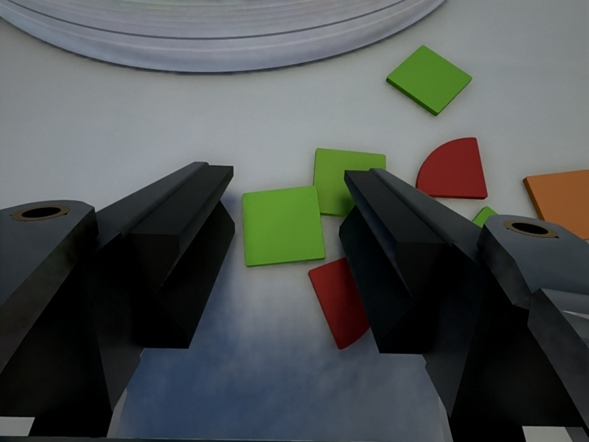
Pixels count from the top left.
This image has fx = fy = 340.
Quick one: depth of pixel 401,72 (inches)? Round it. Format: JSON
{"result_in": 6}
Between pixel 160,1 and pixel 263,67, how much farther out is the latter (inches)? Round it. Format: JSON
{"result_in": 1}
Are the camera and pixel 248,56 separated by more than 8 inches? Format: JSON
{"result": false}
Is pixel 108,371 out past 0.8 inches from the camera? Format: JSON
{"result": true}
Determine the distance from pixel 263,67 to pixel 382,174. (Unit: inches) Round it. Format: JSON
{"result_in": 3}
